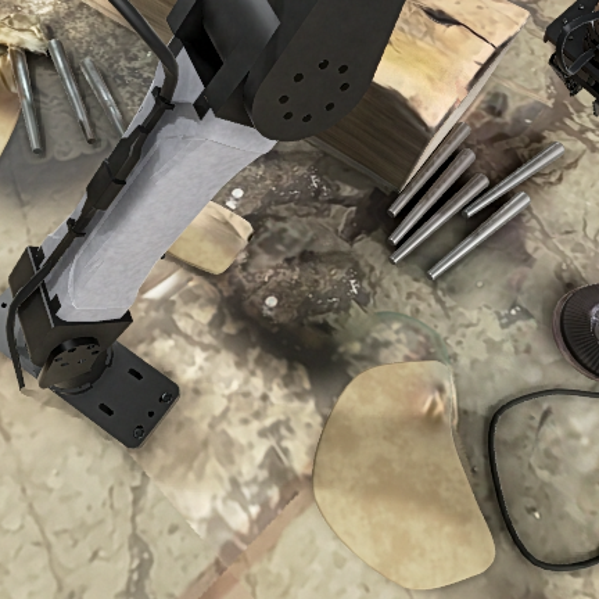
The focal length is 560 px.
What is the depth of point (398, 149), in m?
0.56
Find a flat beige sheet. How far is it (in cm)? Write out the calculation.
Pixel: (387, 494)
Opposite edges: (314, 500), (461, 463)
Span in the image = sqrt((461 - 314)^2 + (500 - 463)^2) = 152 px
Actual span: about 14.0 cm
Distance from the camera = focal length * actual span / span in the image = 560 * 14.0 / 152 = 51.6 cm
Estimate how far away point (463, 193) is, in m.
0.62
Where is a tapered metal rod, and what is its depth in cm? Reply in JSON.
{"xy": [492, 196], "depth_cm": 62.2}
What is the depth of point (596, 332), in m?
0.57
